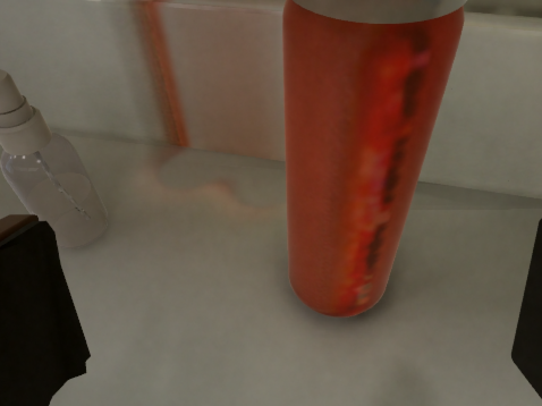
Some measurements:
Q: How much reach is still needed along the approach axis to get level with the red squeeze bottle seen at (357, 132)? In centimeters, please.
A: roughly 6.3 cm
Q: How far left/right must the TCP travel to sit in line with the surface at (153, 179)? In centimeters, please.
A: 9.0 cm to the left
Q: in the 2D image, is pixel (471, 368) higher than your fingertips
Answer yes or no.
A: no
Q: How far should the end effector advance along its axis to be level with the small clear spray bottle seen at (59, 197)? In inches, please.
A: roughly 5.5 in
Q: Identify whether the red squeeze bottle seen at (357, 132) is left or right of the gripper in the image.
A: right
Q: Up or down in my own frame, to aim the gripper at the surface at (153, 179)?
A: down
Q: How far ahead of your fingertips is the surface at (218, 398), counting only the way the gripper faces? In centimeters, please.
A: roughly 8.5 cm
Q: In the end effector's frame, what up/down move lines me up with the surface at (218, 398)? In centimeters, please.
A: 10.2 cm down
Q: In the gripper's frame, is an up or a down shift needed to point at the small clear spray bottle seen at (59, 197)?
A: down
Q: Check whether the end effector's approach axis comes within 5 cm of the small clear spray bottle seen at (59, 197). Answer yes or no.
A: no
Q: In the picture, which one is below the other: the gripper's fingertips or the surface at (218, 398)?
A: the surface at (218, 398)
